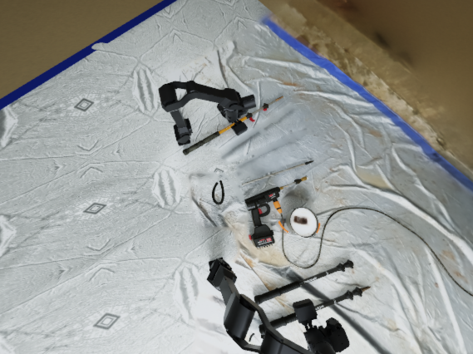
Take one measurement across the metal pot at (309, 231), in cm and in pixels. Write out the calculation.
Actual size ≈ 13.7 cm
Opposite edges: (292, 232), (313, 211)
Apparent size = √((313 - 292)² + (232 - 211)²) = 30 px
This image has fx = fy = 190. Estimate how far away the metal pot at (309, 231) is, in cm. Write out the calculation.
Depth = focal length × actual size / apparent size = 190 × 13.7 / 30 = 86.8 cm
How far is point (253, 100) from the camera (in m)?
0.807
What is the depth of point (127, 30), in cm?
125.5
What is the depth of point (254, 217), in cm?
86.8
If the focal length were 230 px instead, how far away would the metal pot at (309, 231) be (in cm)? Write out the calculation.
Depth = focal length × actual size / apparent size = 230 × 13.7 / 30 = 105.0 cm
